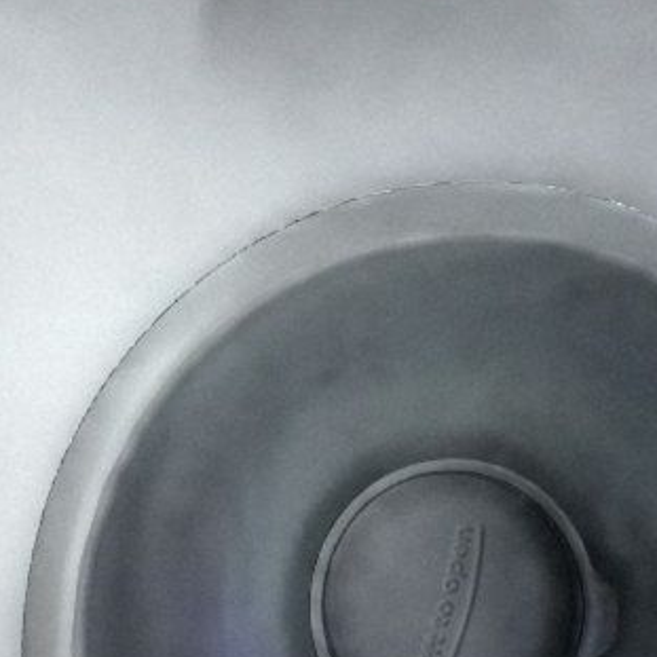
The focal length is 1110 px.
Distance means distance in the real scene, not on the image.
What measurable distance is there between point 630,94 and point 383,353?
7.9 centimetres

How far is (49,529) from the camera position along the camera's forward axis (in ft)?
0.670

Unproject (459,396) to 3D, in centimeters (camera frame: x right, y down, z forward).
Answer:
(3.1, 1.6, 26.0)

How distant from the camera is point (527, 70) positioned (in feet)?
0.691

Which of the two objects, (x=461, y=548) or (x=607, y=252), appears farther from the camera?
(x=461, y=548)

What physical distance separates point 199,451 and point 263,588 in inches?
1.66

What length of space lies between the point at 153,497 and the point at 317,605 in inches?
1.95

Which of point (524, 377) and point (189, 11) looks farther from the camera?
point (524, 377)

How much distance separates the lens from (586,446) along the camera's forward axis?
0.258m

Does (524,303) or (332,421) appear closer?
(524,303)

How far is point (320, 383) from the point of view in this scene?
248mm

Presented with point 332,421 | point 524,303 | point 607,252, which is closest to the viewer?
point 607,252

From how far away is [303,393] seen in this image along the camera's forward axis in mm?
248

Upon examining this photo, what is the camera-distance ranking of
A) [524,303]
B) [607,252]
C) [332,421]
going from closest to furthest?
[607,252] → [524,303] → [332,421]

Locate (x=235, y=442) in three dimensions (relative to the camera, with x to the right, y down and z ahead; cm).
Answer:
(-2.0, 2.5, 24.3)

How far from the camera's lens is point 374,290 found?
229mm

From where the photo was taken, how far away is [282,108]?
8.30 inches

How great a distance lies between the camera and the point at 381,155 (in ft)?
0.689

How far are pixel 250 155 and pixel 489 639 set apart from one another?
0.415ft

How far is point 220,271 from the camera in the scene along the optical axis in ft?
0.677

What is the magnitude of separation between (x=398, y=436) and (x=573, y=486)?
0.043 metres

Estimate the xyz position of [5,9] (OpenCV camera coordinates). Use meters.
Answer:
(-0.061, -0.061, 0.212)

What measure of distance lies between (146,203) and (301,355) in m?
0.050
